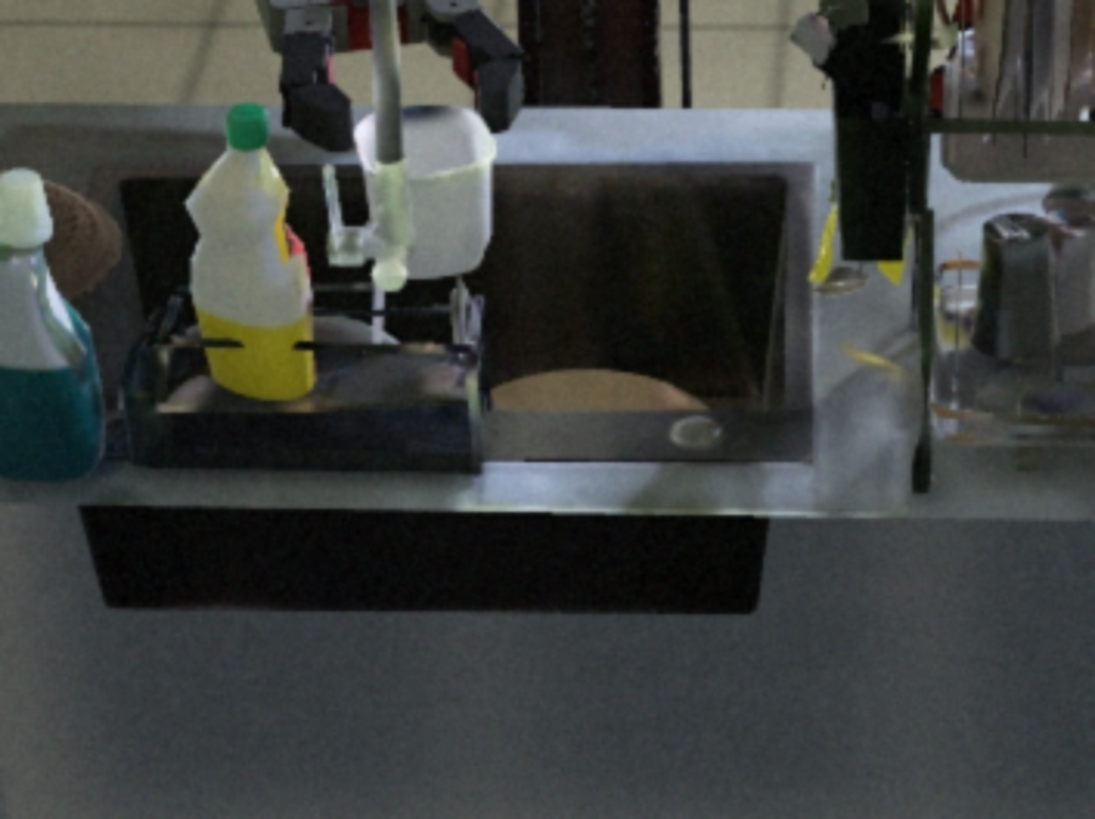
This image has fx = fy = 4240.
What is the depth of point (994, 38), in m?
3.23
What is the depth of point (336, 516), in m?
3.45
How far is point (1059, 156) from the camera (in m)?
3.13
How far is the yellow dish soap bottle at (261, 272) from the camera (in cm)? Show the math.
Physical size ≈ 8.8 cm
Edges: (192, 277), (306, 269)
Size in pixels = √((306 - 192)² + (277 - 269)²) = 114 px
Distance = focal length × physical size / size in pixels = 4240 × 8.8 / 114 = 327.3 cm
